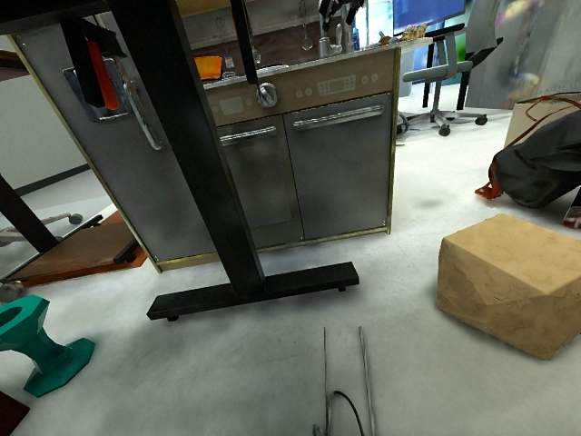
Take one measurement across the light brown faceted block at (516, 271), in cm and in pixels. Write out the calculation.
True span ≈ 24.5 cm
Edge pixels: (493, 336), (533, 224)
Span in pixels = sqrt((533 - 493)^2 + (336 - 224)^2) = 119 px
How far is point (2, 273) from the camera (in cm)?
109.1
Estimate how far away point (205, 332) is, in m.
0.588
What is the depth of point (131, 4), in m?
0.299
